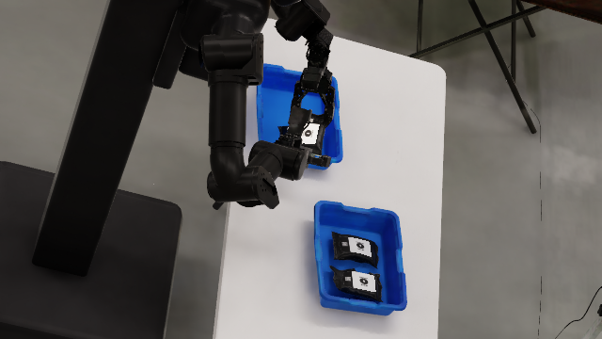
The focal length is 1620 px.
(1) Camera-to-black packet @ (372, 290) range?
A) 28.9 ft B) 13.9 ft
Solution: B)
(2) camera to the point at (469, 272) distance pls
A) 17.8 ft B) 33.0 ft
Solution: A)
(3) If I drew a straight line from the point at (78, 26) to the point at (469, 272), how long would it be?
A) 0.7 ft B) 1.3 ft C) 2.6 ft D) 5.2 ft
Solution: D)
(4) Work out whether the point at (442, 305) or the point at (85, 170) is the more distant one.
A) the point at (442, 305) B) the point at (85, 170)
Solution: A)
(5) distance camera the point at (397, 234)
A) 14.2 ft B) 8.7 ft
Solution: A)
